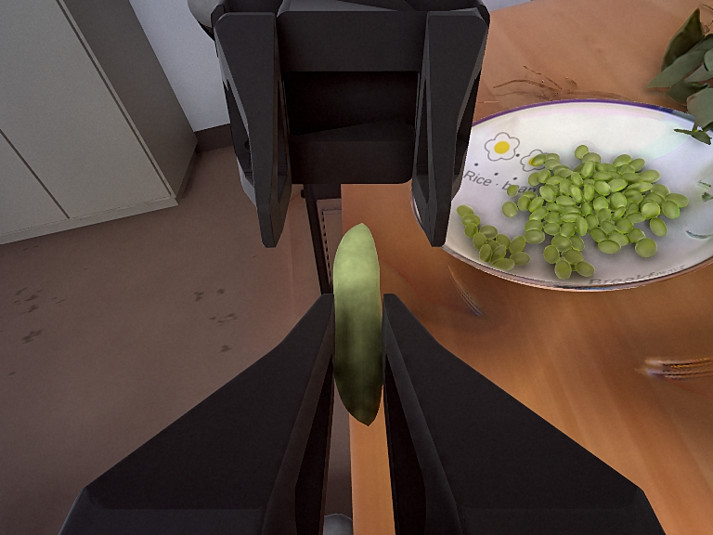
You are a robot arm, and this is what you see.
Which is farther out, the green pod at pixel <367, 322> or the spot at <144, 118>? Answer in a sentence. Of the green pod at pixel <367, 322> and the spot at <144, 118>, the one sitting further away is the spot at <144, 118>.
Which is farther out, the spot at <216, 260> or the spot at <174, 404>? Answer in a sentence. Of the spot at <216, 260> and the spot at <174, 404>, the one sitting further away is the spot at <216, 260>.
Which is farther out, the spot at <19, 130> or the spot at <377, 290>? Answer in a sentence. Of the spot at <19, 130> and the spot at <377, 290>, the one sitting further away is the spot at <19, 130>.
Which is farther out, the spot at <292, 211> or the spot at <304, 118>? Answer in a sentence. Of the spot at <292, 211> and the spot at <304, 118>, the one sitting further away is the spot at <292, 211>.
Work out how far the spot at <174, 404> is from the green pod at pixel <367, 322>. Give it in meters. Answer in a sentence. The distance from the spot at <174, 404> to the green pod at pixel <367, 322> is 1.28 meters.
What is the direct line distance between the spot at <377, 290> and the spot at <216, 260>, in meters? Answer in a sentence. The actual distance between the spot at <377, 290> and the spot at <216, 260> is close to 1.60 meters.
